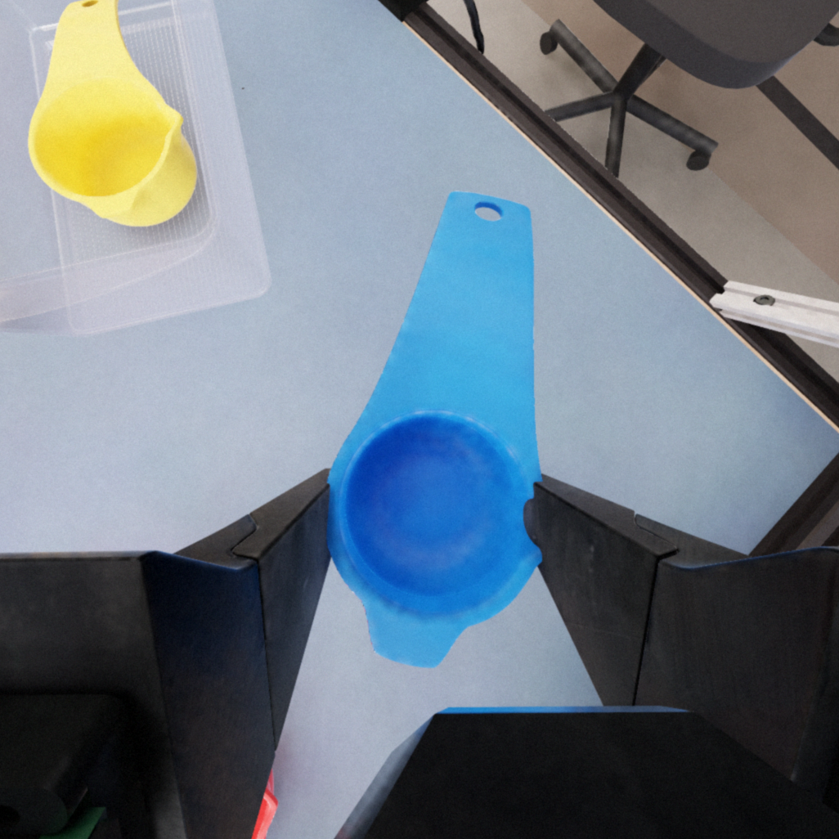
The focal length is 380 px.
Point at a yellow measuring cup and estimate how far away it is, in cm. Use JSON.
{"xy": [98, 107], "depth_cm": 20.8}
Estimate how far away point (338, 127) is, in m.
0.24
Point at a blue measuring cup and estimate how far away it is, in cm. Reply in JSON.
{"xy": [414, 500], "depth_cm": 11.5}
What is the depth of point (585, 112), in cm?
106.9
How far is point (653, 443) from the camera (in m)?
0.22
